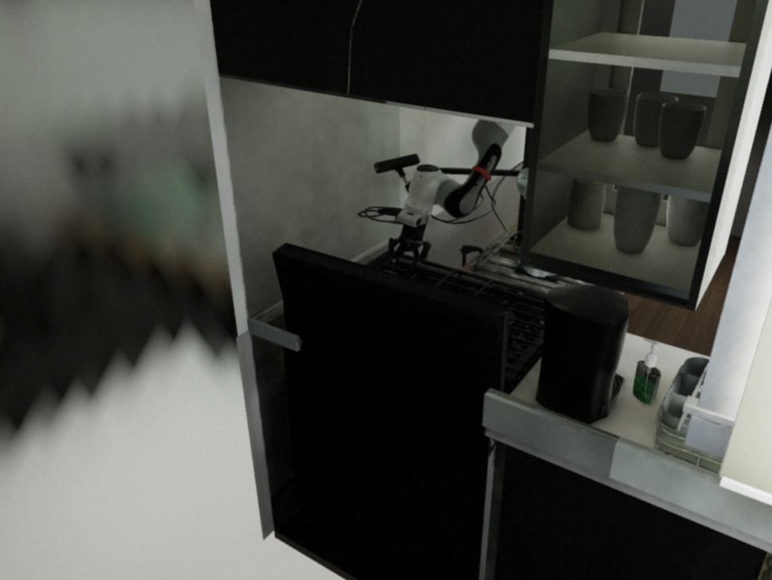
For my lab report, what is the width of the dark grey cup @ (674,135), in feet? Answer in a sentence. A gripper closing on the dark grey cup @ (674,135) needs an opening of about 0.3 feet.
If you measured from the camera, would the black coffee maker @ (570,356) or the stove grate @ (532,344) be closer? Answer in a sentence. Of the black coffee maker @ (570,356) and the stove grate @ (532,344), the one in front from the camera's view is the black coffee maker.
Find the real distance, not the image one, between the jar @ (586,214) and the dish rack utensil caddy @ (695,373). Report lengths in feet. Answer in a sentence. The jar @ (586,214) and the dish rack utensil caddy @ (695,373) sit about 1.9 feet from each other.
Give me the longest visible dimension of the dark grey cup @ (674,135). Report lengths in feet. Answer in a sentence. The longest measurement of the dark grey cup @ (674,135) is around 0.4 feet.
